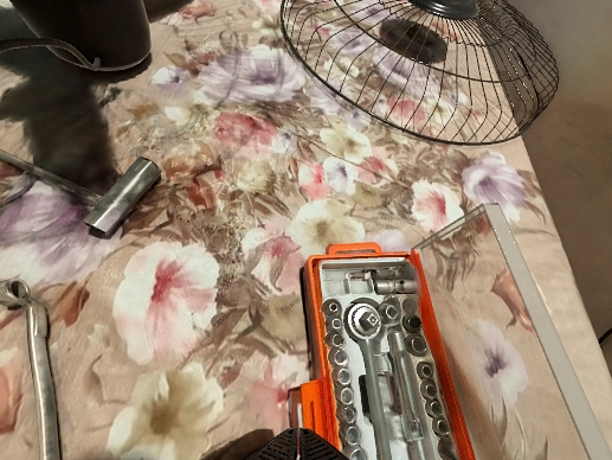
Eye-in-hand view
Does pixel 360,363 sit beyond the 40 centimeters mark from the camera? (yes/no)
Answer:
no
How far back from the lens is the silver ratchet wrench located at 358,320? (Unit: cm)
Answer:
Somewhere near 18.4 centimeters.
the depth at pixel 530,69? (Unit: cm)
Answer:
The depth is 37.1 centimeters.
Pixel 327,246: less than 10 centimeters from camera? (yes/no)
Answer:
no
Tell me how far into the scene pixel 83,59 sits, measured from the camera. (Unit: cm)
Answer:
About 22.6 centimeters from the camera.
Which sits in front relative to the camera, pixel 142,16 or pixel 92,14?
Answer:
Pixel 92,14 is nearer the lens.
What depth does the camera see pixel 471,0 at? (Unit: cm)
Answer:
Pixel 471,0 sits about 39.3 centimeters away.
